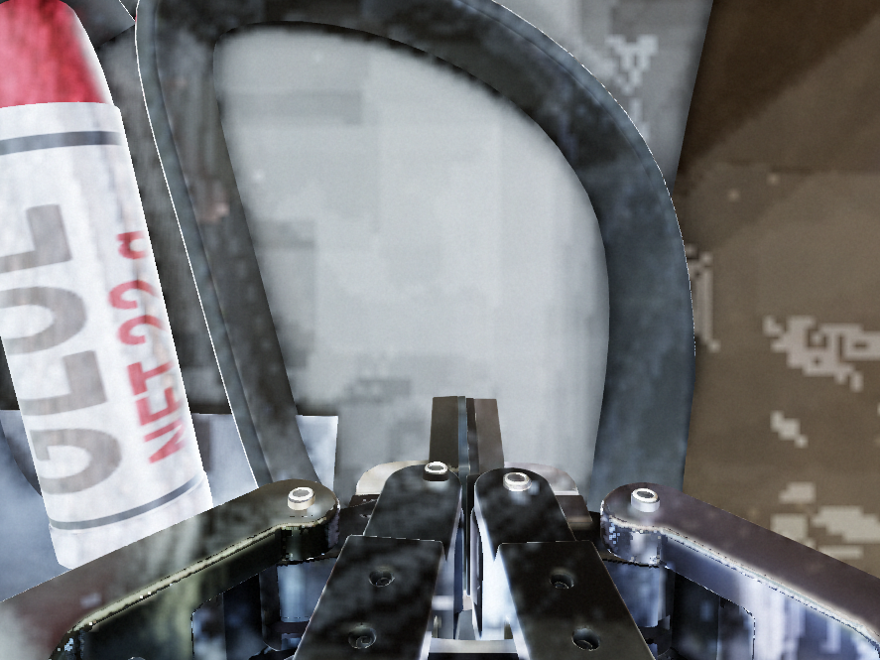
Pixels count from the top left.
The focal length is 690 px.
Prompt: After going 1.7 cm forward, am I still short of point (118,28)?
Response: Yes

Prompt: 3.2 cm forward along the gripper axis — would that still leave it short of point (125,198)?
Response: No

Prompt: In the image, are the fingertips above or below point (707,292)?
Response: Below

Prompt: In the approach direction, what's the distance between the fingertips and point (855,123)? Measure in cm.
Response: Approx. 1.0 cm

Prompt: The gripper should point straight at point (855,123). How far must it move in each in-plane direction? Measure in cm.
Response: 8.5 cm to the right, 6.9 cm up

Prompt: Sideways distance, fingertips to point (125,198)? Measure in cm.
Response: 7.7 cm to the left

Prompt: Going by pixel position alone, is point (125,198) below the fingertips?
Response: No

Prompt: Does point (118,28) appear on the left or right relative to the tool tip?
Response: Left

